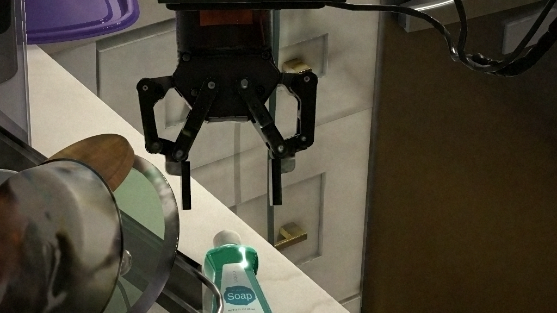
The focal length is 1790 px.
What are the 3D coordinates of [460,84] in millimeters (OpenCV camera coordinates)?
(228, -90, 2236)

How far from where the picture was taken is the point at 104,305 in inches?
48.27

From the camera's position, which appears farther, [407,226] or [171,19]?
[407,226]

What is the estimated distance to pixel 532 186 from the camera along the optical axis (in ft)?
7.94

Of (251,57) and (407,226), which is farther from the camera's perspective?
(407,226)

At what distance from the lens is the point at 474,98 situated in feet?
7.43

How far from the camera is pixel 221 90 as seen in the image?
1.39 metres

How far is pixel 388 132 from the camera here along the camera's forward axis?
2.20 metres

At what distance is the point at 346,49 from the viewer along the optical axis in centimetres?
209.6

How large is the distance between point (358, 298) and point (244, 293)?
95.0 centimetres

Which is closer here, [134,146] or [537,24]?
[537,24]

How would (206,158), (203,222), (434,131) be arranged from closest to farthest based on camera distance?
(203,222) → (206,158) → (434,131)

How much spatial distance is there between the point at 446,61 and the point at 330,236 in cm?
26.1

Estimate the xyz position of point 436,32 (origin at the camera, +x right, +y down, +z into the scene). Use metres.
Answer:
(0.191, -0.150, 2.165)

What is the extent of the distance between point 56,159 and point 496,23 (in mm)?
1054

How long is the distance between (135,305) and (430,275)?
3.883 ft

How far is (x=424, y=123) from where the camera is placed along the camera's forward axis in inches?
87.77

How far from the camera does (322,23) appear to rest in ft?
6.74

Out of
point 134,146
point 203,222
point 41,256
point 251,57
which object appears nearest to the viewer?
point 41,256

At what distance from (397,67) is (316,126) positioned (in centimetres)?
12.5

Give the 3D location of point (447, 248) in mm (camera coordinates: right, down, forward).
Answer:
(225, 122, 2376)

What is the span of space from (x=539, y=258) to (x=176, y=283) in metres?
1.31

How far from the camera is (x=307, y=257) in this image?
223.9 cm
